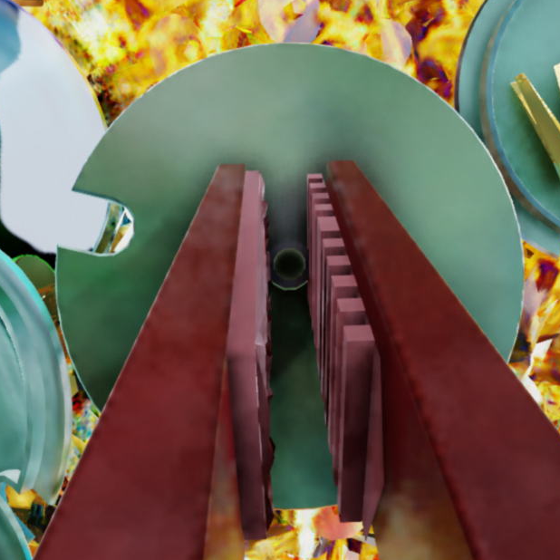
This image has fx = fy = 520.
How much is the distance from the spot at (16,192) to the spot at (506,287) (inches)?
3.9 inches.
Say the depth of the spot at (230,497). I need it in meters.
0.035 meters.
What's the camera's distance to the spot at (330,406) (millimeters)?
52 millimeters.
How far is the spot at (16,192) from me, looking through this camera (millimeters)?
113 millimeters.
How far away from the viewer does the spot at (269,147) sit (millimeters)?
86 millimeters.
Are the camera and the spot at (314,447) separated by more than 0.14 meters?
No.
